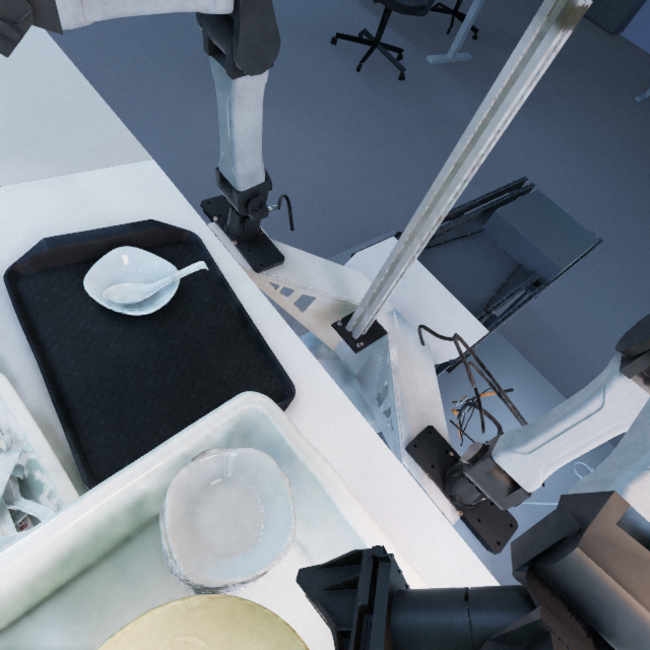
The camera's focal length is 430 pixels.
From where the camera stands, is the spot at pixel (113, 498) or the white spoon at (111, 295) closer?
the spot at pixel (113, 498)

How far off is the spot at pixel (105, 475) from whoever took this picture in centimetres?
54.0 cm

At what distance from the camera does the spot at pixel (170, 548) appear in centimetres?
41.0 cm

